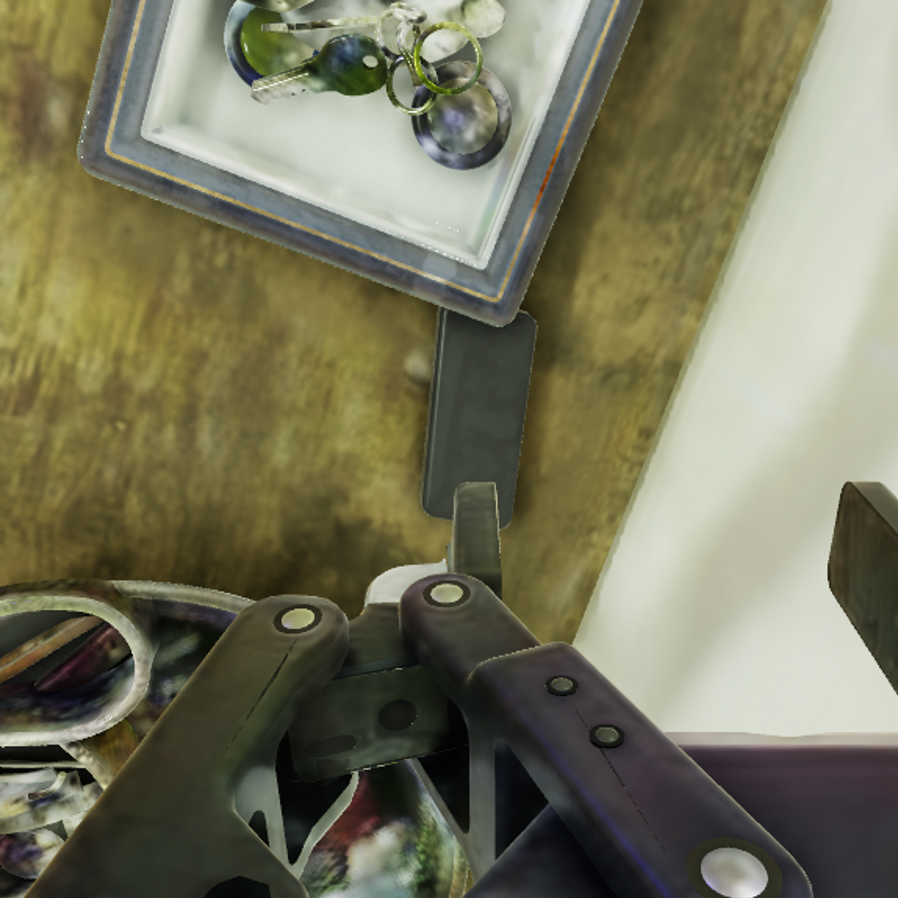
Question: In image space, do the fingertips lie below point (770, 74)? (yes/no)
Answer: yes

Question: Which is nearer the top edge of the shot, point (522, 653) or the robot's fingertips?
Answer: the robot's fingertips

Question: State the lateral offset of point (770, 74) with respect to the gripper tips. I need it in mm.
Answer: 81 millimeters to the right

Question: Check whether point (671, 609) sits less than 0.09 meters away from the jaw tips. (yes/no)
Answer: no

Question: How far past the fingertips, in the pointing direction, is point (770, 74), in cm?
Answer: around 25.0 centimeters

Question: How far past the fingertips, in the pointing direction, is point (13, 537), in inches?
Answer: around 7.7 inches

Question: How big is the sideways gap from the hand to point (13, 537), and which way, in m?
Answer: 0.230 meters to the left

